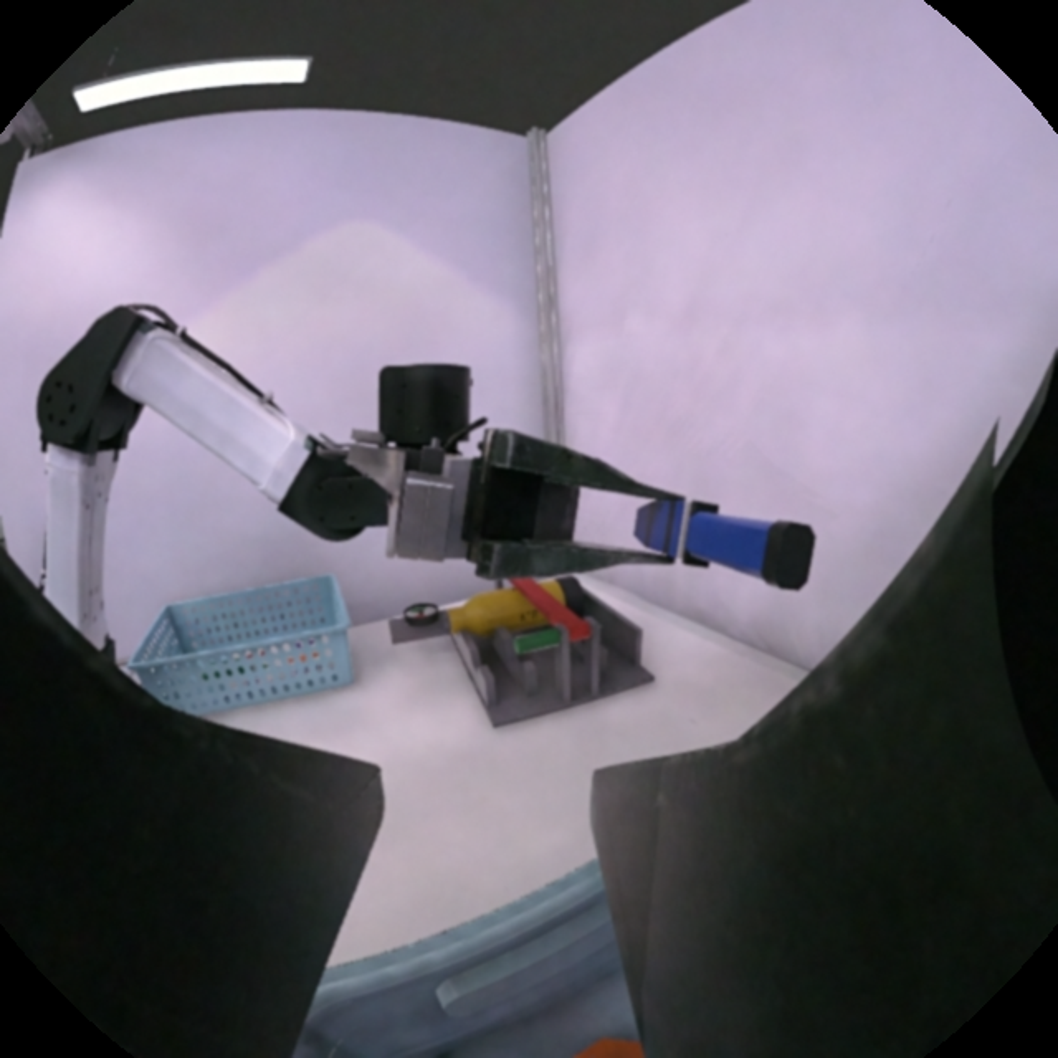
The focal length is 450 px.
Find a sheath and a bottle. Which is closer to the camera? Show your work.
Sheath: pixel (663, 531), depth ≈ 27.0 cm
Bottle: pixel (490, 604), depth ≈ 57.0 cm
Comparison: 27.0 < 57.0
Closer to the camera: sheath
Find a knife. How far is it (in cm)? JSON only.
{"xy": [782, 569], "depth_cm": 15.2}
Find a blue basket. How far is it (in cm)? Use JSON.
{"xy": [185, 675], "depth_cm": 40.1}
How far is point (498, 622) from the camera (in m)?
0.568
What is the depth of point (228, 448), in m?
0.276
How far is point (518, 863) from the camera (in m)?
0.269
